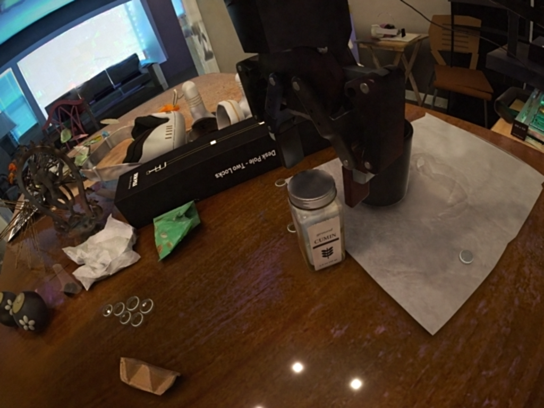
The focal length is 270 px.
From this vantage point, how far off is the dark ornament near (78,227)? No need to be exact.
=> 39 cm or so.
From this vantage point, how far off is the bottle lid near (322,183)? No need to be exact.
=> 23 cm or so.
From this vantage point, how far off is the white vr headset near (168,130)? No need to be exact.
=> 46 cm or so.
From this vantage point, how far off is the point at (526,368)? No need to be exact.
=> 14 cm or so.
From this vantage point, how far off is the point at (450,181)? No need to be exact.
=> 33 cm or so.
